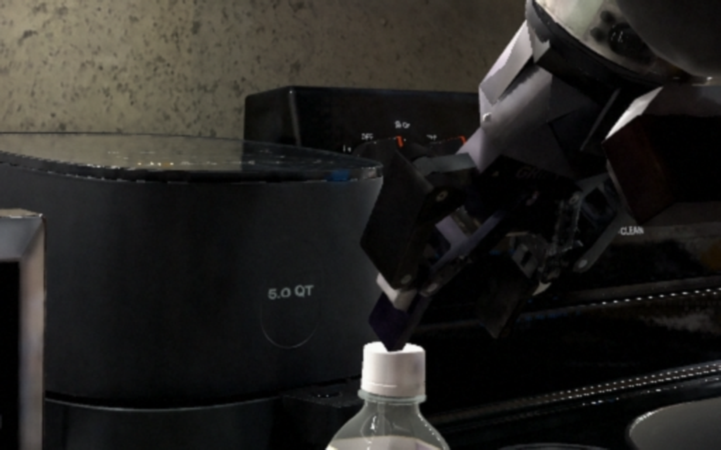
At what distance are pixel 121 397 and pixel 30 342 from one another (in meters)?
0.184

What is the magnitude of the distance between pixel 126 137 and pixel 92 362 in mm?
271

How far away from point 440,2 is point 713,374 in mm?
471

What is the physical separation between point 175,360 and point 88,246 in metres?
0.083

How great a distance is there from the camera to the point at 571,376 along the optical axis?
1301mm

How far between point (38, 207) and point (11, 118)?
224 millimetres

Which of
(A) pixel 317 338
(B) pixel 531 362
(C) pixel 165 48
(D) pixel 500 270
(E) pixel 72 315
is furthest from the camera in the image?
(B) pixel 531 362

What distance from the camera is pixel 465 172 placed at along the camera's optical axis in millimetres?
572

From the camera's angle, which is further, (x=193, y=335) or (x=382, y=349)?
(x=193, y=335)

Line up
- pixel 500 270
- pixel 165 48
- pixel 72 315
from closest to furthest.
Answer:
pixel 500 270 → pixel 72 315 → pixel 165 48

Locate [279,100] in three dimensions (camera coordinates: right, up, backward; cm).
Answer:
(-6.2, 9.6, -107.5)

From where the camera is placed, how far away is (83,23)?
1.066 m

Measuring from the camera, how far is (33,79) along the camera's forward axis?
1043 mm

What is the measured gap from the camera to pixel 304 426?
828 millimetres

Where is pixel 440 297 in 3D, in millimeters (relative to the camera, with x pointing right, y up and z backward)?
(66, -60, -1159)

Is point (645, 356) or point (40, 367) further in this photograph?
point (645, 356)

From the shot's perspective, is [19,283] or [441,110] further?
[441,110]

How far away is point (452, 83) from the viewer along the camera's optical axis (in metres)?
1.336

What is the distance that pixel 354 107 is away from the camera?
1.104m

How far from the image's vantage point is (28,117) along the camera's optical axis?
41.08 inches

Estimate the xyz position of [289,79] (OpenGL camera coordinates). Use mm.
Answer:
(-61, 126, -1204)

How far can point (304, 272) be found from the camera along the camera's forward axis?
866 millimetres

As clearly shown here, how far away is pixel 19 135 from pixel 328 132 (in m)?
0.236
